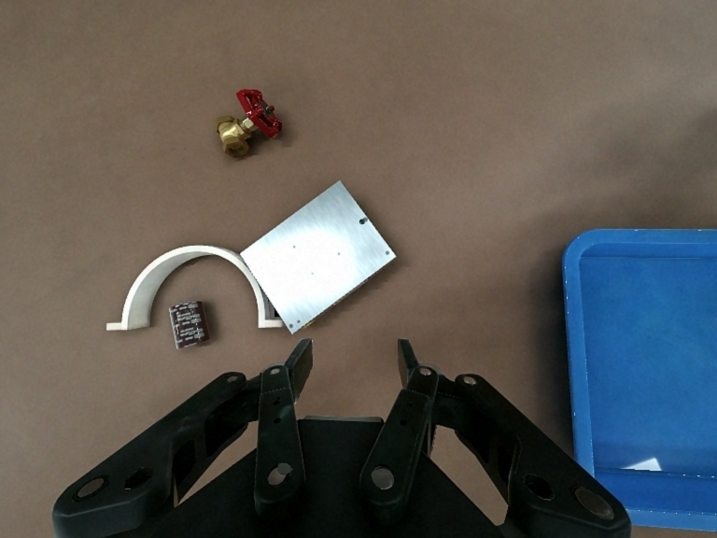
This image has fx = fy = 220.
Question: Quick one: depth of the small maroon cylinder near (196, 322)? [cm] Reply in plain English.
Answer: The small maroon cylinder near (196, 322) sits 23.9 centimetres from the camera.

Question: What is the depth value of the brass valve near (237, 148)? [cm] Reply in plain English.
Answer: The range from the camera to the brass valve near (237, 148) is 27.4 centimetres.

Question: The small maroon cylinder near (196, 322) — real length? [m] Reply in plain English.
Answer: At full length, the small maroon cylinder near (196, 322) measures close to 0.045 metres.

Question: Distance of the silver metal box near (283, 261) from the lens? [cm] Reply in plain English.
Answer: The distance between the lens and the silver metal box near (283, 261) is 22.3 centimetres.

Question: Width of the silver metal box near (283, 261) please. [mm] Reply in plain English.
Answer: The true width of the silver metal box near (283, 261) is 128 millimetres.

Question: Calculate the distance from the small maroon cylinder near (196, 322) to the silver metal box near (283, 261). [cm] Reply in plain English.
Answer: The estimated distance from the silver metal box near (283, 261) to the small maroon cylinder near (196, 322) is 12.1 centimetres.

